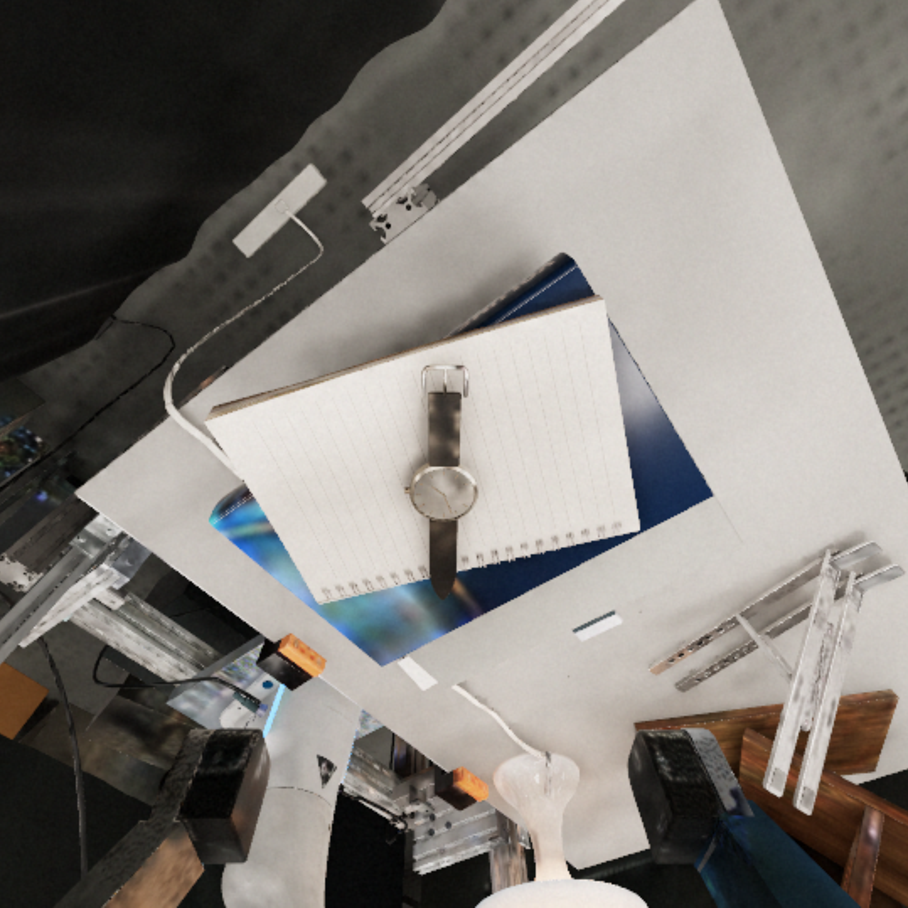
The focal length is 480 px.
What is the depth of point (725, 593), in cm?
49.3
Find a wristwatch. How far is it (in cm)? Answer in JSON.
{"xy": [437, 494], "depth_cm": 24.1}
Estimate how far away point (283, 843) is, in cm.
52.2
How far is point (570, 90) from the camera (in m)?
1.013
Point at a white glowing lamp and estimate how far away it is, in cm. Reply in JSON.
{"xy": [524, 775], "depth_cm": 60.9}
